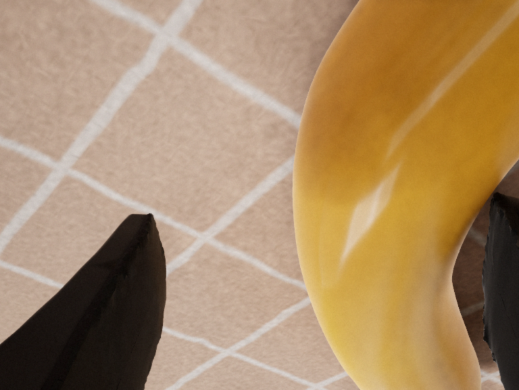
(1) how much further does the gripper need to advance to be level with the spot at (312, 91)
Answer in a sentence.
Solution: The along-axis distance from the fingertips to the spot at (312, 91) works out to 8 millimetres.
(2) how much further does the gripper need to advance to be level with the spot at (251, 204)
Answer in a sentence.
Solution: The along-axis distance from the fingertips to the spot at (251, 204) works out to 34 millimetres.
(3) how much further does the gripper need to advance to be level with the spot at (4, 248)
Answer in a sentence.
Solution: The along-axis distance from the fingertips to the spot at (4, 248) works out to 41 millimetres.
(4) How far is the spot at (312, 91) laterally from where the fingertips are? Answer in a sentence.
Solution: To line the gripper up with the spot at (312, 91), it needs to move 2 millimetres left.
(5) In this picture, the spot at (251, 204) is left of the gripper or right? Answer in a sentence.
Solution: To reach the spot at (251, 204), the hand has to go left.
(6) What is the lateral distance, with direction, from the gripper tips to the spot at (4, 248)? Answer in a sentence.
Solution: Relative to the jaws, the side-to-side position of the spot at (4, 248) is 87 millimetres left.
